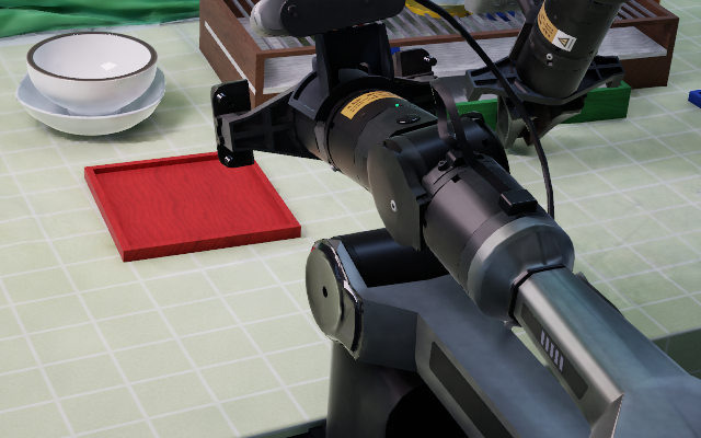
Tell me the distance between the camera and pixel (646,197).
=> Pixel (646,197) sits 1175 millimeters from the camera.
How far is the red tray located at (190,216) from where the picture was taken?
=> The depth at the red tray located at (190,216) is 1090 millimeters.
Depth estimate for the white bowl located at (94,67), please.
=> Measured from the camera, the white bowl located at (94,67) is 1267 millimeters away.
Please determine how far apart the white bowl located at (94,67) and the red tray located at (190,216) are.
=> The segment joining the white bowl located at (94,67) and the red tray located at (190,216) has a length of 248 millimeters.
